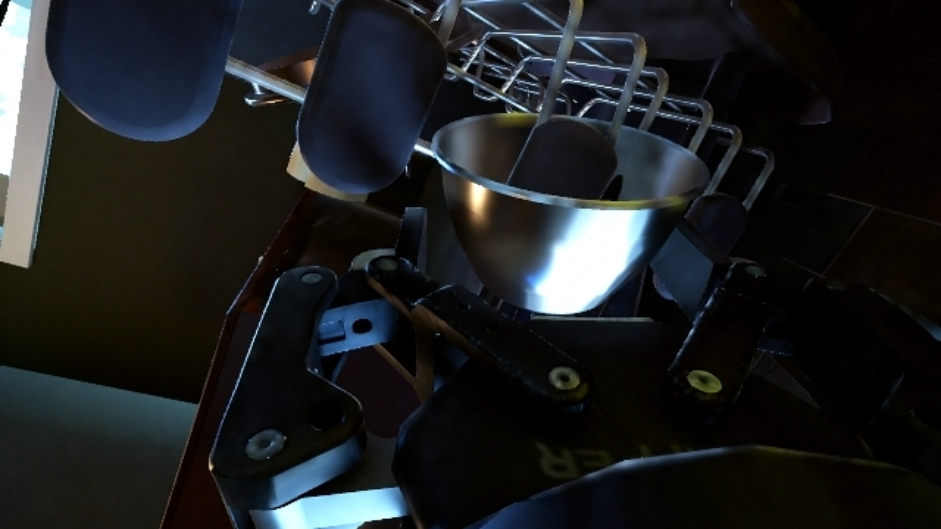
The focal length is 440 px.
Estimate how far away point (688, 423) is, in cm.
7.9
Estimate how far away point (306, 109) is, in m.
0.134
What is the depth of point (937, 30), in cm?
16.1
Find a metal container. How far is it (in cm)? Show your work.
Position in the image: (485, 216)
Opposite edges: (445, 200), (673, 231)
Apparent size = sqrt((673 - 445)^2 + (231 - 200)^2) = 230 px
Real size: about 7.0 cm
Depth = focal length * real size / apparent size = 440 * 7.0 / 230 = 13.4 cm
